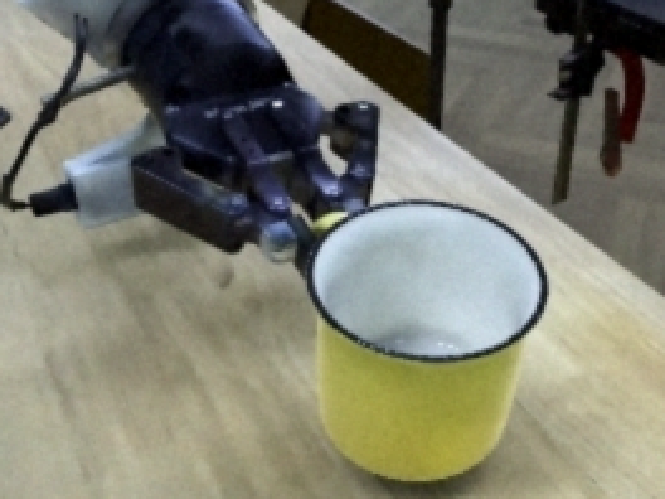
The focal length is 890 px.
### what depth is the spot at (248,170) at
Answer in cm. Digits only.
42.3

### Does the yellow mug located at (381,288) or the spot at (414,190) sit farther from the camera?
spot at (414,190)

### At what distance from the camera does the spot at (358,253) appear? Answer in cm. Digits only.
38.2

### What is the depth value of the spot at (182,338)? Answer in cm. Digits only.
48.7

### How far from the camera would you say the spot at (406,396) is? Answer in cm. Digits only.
33.3

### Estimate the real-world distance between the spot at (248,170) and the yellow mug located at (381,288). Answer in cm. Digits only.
8.3

